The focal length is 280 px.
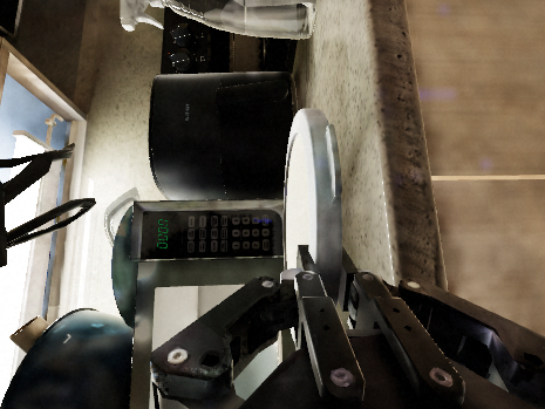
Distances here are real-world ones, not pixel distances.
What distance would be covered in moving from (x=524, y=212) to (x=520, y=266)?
4.4cm

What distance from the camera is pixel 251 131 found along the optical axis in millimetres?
539

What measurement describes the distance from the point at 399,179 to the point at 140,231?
0.369m

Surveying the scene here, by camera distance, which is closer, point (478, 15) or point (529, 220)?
point (529, 220)

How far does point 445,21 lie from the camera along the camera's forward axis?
0.267m

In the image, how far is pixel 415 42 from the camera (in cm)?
25.9

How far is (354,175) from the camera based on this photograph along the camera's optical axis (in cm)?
25.3

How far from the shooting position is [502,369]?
83 mm

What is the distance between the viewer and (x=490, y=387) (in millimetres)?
74

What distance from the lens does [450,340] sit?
0.104 m

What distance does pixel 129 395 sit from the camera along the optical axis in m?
0.412

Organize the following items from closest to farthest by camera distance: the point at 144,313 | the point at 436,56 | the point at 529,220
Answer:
the point at 529,220 → the point at 436,56 → the point at 144,313

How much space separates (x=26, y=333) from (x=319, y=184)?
500mm

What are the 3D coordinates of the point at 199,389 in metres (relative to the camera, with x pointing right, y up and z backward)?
(-0.020, -0.050, -0.073)

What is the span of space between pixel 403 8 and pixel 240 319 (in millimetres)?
260

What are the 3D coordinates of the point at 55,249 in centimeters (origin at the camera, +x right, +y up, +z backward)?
(-57.4, -12.1, -75.3)

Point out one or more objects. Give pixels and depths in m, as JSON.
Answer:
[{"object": "round lid", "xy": [302, 222], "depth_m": 0.194}, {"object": "clear spray bottle", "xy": [244, 9], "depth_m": 0.396}]

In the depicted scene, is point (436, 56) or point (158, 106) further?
point (158, 106)
